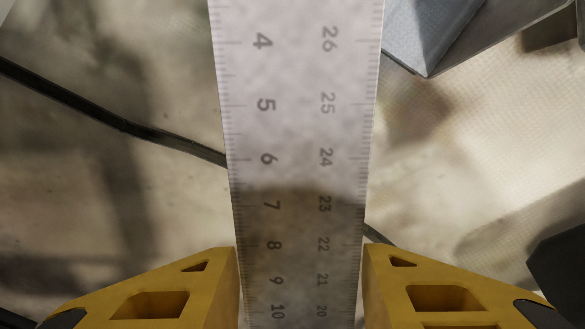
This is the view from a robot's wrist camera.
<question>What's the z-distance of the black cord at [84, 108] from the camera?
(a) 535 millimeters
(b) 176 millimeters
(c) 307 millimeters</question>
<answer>(b)</answer>
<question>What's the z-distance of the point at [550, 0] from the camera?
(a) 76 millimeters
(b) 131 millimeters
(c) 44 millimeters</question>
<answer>(b)</answer>
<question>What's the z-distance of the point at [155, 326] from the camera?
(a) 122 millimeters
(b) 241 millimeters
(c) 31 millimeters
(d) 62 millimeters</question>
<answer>(d)</answer>
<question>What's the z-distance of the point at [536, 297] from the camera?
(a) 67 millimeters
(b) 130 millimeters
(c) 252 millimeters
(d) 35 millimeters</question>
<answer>(a)</answer>
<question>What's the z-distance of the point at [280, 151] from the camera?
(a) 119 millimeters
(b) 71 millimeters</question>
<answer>(b)</answer>
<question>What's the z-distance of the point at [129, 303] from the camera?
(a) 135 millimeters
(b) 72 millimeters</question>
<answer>(b)</answer>
